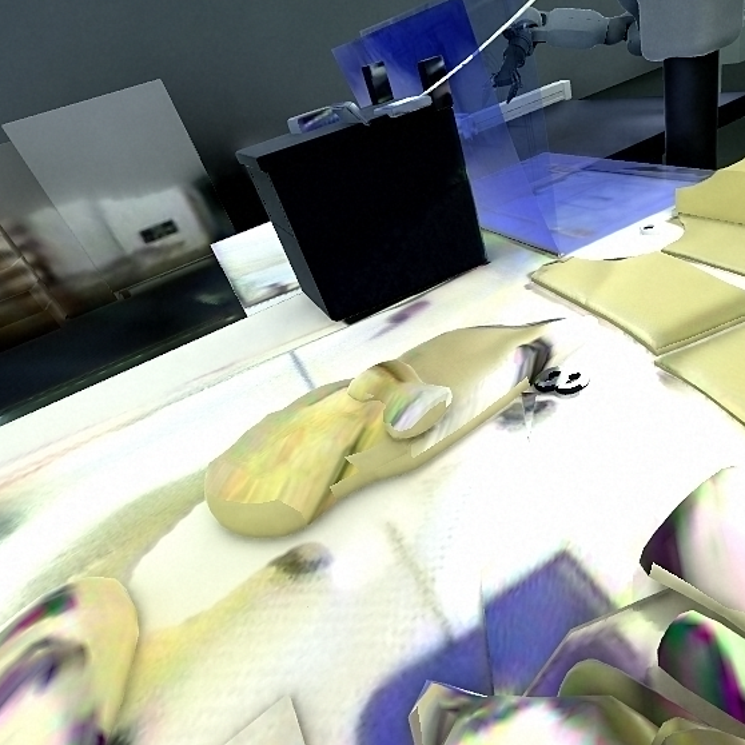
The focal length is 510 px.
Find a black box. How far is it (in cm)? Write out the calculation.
Pixel: (345, 172)
Edge pixels: (336, 103), (411, 292)
Size in the image = sqrt((411 - 336)**2 + (292 - 103)**2) = 203 px
Physical size ~ 38.7 cm
Depth = focal length * physical size / size in the image = 510 * 38.7 / 203 = 97.2 cm
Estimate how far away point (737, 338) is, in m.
0.686
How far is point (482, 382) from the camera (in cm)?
70.4
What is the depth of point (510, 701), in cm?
34.7
